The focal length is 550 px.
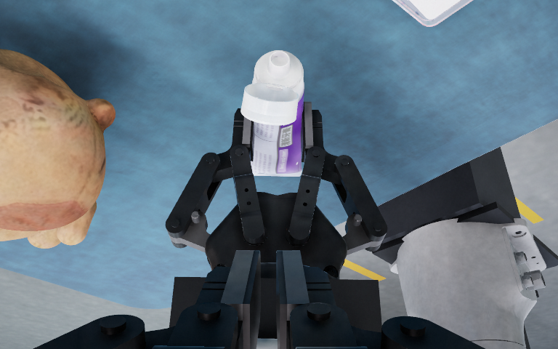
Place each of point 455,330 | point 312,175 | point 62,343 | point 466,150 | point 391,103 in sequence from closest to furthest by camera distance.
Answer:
point 62,343 → point 312,175 → point 391,103 → point 466,150 → point 455,330

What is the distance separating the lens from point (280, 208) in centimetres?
33.1

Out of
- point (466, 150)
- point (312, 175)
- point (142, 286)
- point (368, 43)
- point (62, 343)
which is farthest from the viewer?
point (142, 286)

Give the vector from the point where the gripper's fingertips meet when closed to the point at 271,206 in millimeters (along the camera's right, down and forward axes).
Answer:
(-1, -14, 180)

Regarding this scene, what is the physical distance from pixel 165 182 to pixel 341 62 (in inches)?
9.59

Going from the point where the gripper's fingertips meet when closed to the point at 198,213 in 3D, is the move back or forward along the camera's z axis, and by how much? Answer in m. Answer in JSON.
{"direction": "forward", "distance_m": 0.176}

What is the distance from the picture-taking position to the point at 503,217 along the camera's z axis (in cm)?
63.2

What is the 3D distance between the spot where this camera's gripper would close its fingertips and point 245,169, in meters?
0.195

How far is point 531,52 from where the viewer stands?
0.431 metres

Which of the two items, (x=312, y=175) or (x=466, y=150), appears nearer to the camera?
(x=312, y=175)

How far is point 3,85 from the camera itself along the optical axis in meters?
0.334

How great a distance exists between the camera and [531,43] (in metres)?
0.423

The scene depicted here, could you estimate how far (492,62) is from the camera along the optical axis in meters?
0.439

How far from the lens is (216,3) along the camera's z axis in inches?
15.41

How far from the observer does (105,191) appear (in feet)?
1.959

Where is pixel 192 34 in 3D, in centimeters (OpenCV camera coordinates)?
(-6.5, -10.6, 41.5)

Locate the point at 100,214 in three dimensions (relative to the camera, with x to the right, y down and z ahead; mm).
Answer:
(-208, 46, 637)

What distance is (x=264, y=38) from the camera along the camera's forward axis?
1.370ft

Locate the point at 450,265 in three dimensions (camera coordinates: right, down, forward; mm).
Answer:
(197, 104, 629)

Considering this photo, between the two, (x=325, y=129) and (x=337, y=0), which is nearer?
(x=337, y=0)

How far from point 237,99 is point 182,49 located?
0.070m

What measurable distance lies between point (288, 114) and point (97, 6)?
0.186 metres

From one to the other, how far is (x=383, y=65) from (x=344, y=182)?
0.145m

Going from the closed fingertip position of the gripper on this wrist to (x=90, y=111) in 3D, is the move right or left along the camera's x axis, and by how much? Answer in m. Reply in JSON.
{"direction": "left", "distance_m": 0.126}

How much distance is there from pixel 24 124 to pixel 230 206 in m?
0.319

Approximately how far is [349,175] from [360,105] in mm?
155

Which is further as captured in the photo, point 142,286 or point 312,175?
point 142,286
